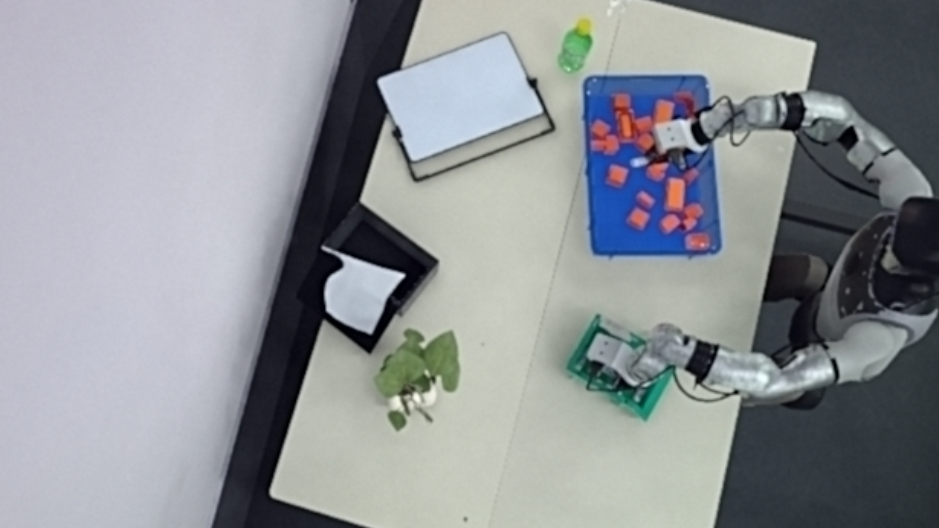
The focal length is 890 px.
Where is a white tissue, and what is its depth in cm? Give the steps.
Location: (345, 290)
Edge pixels: (342, 321), (363, 262)
Size in pixels = sqrt((363 - 342)^2 + (321 - 262)^2) = 63 px
Real size: about 12.1 cm
Depth = focal length * real size / size in pixels = 890 * 12.1 / 63 = 170.9 cm
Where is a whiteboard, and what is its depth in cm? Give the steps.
Location: (425, 113)
Edge pixels: (391, 132), (537, 78)
Size in pixels = sqrt((537 - 391)^2 + (132 - 78)^2) = 156 px
Real size: about 32.3 cm
Depth = focal length * real size / size in pixels = 890 * 32.3 / 156 = 184.3 cm
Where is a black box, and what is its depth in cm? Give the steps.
Location: (361, 243)
Edge pixels: (329, 324), (401, 231)
Size in pixels = sqrt((401 - 329)^2 + (324 - 231)^2) = 118 px
Real size: about 22.8 cm
Depth = focal length * real size / size in pixels = 890 * 22.8 / 118 = 172.0 cm
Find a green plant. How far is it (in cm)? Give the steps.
Location: (413, 370)
Edge pixels: (388, 419), (451, 329)
Size in pixels = sqrt((451 - 388)^2 + (419 - 329)^2) = 110 px
Real size: about 18.3 cm
Depth = focal length * real size / size in pixels = 890 * 18.3 / 110 = 148.1 cm
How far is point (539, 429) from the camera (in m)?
1.700
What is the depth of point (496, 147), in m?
1.824
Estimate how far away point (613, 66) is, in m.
1.857
